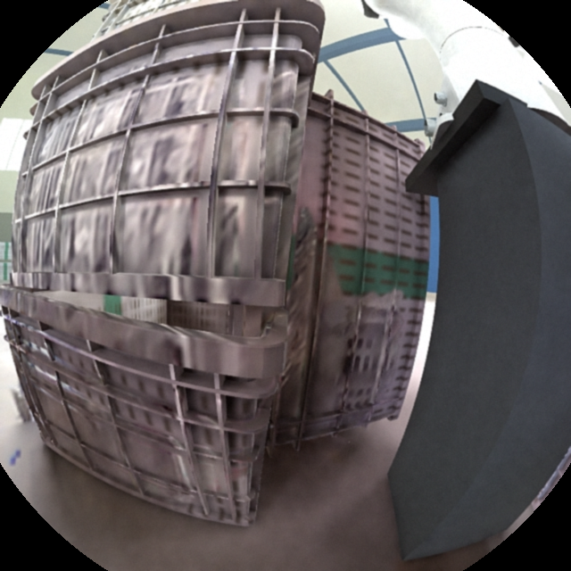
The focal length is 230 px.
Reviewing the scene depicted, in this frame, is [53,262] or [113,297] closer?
[53,262]

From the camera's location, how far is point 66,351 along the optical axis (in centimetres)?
13.2

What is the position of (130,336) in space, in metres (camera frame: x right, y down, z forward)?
(-0.089, 0.030, 0.111)

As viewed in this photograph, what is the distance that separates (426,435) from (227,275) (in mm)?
227

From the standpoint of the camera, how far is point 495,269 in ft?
0.354

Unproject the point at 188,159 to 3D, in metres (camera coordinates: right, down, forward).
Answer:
(-0.058, -0.075, 0.116)

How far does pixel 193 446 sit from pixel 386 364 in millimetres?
267

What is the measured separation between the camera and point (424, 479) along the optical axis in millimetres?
131

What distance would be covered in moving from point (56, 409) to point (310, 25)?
42.8 centimetres

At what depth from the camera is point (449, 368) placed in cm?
15.5

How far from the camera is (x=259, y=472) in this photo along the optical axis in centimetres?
15.7

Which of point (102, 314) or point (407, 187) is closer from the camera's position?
point (102, 314)

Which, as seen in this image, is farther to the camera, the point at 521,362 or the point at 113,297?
the point at 113,297

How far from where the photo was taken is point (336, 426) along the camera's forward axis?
0.276 meters

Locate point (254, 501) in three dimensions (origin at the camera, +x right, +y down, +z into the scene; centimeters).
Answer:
(-3.1, 21.9, 16.1)

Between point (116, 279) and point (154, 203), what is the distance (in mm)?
53

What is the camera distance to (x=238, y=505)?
0.483ft

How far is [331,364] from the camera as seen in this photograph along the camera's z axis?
0.871 ft

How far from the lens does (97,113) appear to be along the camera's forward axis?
0.346ft

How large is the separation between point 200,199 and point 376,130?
0.287 metres

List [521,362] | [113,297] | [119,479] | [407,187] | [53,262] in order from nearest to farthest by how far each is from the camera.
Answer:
1. [521,362]
2. [53,262]
3. [119,479]
4. [407,187]
5. [113,297]

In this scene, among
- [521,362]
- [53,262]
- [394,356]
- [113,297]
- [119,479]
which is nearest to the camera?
[521,362]

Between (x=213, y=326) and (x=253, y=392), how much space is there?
50.3cm
